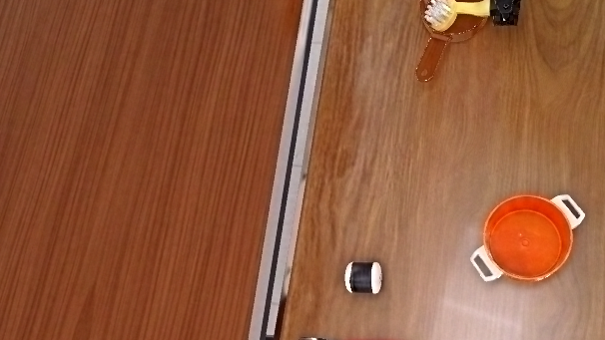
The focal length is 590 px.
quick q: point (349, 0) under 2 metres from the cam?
Yes

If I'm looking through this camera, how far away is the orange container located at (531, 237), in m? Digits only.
0.596

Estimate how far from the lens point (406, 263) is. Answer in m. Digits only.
0.631

